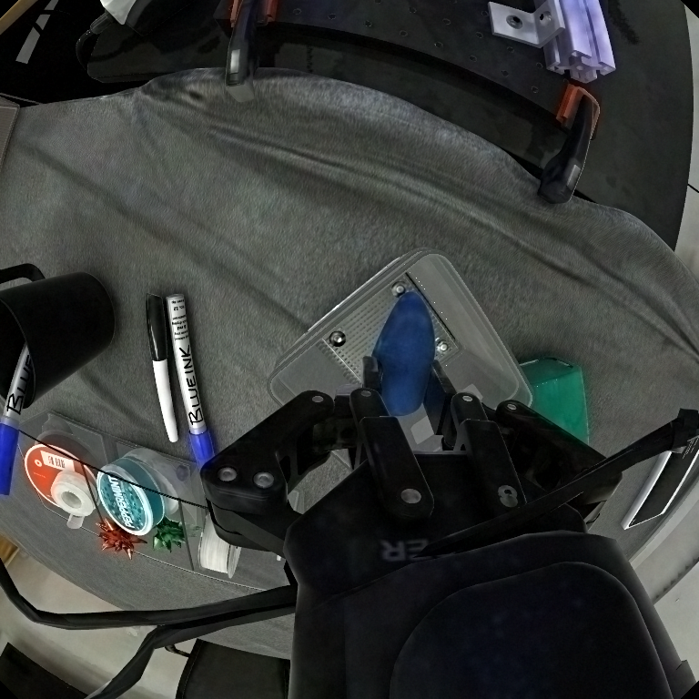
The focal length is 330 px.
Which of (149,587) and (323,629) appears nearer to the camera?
(323,629)

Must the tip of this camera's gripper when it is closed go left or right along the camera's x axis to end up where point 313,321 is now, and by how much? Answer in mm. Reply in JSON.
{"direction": "left", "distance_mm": 52}

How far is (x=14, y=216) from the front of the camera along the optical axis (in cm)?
19.5

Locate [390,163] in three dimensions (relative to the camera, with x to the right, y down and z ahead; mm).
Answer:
(27, -122, 194)

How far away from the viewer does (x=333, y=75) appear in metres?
0.177

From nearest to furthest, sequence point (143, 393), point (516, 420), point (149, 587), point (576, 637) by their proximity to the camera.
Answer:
point (576, 637), point (516, 420), point (143, 393), point (149, 587)

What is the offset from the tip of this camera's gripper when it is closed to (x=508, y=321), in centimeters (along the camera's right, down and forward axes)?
(9.5, -3.6, 6.3)

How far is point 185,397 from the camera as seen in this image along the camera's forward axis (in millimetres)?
243

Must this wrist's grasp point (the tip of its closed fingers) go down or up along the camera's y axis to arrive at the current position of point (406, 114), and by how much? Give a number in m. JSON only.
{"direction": "up", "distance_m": 0.158}

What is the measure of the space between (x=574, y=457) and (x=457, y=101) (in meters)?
0.234

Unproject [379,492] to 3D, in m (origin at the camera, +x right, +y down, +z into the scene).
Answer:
(0.007, 0.035, 0.076)

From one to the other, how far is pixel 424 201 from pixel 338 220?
59mm

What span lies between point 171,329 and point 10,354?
0.491 feet

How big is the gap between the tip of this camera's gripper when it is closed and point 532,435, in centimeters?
7.8

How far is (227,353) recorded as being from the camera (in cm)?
24.5

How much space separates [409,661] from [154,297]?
0.253 meters

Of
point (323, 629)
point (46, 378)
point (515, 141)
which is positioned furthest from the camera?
point (515, 141)

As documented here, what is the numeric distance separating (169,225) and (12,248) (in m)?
0.224

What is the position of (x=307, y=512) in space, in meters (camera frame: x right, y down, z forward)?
(-0.010, 0.040, 0.073)

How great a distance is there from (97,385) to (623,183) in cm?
52.2

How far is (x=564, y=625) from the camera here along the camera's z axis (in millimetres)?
20

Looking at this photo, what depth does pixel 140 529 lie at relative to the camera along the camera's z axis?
0.242 metres

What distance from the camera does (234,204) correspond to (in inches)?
8.25

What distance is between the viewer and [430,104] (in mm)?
185

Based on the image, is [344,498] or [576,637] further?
[344,498]

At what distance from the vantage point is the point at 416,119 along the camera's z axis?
168mm
